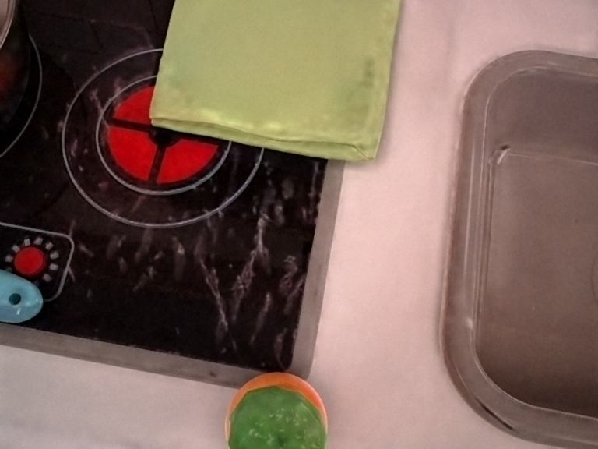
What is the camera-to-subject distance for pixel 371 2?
29.5 centimetres

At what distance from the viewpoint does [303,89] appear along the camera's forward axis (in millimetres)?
275

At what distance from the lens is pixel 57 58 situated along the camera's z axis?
0.927ft

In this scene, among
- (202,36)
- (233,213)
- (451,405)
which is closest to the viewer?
(451,405)

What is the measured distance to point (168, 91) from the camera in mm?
271

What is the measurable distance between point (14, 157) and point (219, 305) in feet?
0.376

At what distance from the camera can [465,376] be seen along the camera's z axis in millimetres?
236

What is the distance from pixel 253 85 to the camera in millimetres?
275

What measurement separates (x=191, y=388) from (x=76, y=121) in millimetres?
131

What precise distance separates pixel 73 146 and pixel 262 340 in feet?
0.397

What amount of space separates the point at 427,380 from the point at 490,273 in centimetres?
10.5

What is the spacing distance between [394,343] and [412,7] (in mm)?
172

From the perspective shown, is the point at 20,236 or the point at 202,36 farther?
the point at 202,36

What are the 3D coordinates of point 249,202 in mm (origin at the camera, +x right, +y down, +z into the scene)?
(-22, -10, 260)

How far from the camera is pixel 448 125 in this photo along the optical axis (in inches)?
11.11

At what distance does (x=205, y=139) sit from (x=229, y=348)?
9.5 cm

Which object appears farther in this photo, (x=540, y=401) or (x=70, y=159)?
(x=540, y=401)

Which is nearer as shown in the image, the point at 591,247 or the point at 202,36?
the point at 202,36

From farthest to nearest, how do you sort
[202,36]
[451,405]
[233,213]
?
[202,36]
[233,213]
[451,405]

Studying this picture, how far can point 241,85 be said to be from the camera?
0.275 metres

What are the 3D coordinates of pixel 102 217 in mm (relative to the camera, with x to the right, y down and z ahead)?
(-84, -3, 256)

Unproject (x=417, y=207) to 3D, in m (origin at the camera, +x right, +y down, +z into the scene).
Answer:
(0.053, -0.007, 0.267)

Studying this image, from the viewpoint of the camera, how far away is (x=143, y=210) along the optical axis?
257 millimetres
